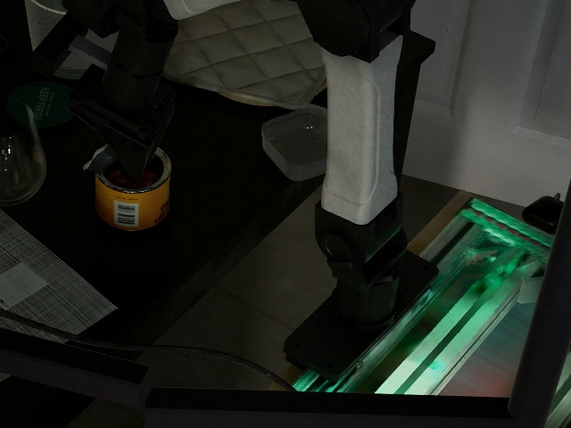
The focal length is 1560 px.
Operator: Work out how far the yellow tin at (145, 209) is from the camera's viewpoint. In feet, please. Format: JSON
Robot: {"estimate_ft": 5.7}
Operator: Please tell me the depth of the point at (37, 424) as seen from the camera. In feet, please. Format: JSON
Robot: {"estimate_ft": 5.3}
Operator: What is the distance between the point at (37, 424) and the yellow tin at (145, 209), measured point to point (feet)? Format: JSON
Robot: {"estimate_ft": 0.9}
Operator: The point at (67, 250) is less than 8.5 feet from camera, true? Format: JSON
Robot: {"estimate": true}
